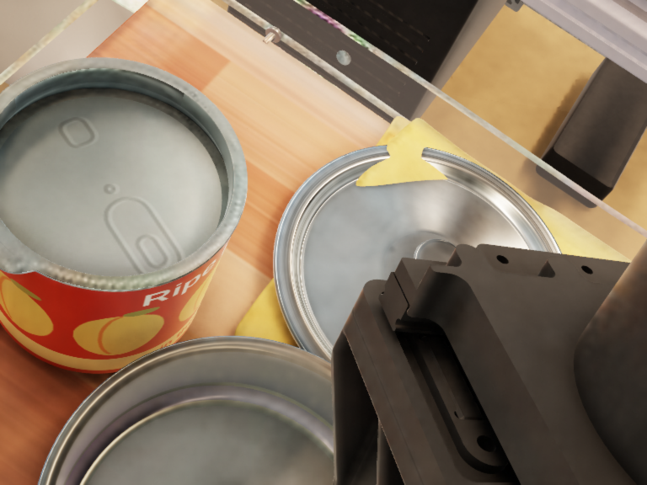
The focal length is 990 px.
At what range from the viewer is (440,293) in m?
0.17

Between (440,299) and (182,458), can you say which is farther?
(182,458)

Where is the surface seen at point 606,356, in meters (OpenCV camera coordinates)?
(0.042, 0.017, 0.145)

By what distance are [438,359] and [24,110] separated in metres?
0.13

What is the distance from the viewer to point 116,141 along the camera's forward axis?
0.25 metres

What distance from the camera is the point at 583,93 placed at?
0.82m

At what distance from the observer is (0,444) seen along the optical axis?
0.25 metres

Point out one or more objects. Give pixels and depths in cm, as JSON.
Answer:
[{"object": "yellow cloth", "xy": [409, 137], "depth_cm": 32.4}]

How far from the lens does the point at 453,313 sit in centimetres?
16.6

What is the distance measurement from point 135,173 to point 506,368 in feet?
0.41

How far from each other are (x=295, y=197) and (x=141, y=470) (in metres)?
0.09

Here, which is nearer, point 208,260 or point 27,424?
point 208,260

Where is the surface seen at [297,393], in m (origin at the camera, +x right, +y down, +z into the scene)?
(-0.007, 0.041, 0.269)

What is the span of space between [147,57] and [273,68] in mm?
42

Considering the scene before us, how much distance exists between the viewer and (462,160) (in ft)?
1.07

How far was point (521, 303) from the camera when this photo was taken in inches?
6.46

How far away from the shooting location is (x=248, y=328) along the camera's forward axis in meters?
0.28

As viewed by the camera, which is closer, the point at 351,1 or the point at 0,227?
the point at 0,227
